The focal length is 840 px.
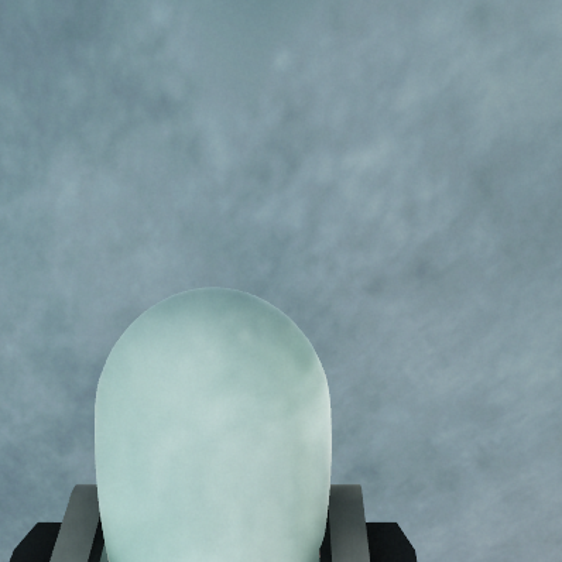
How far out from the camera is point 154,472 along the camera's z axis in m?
0.099

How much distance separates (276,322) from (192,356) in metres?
0.012

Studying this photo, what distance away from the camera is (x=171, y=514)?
0.100m

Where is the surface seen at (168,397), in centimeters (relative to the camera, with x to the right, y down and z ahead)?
(-1.3, 1.4, 9.8)

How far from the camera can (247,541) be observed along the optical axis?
0.332 feet

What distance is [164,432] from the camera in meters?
0.097

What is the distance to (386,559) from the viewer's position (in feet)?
0.379

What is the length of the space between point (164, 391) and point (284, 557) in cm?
2.7

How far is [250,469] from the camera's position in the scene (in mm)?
99

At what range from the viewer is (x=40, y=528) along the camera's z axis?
12.1cm

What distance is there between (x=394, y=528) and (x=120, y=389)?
4.6 cm

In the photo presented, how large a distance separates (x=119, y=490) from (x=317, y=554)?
2.8 cm

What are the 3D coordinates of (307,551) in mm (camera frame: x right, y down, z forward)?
(3, 35, 108)

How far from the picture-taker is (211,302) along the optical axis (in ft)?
0.340
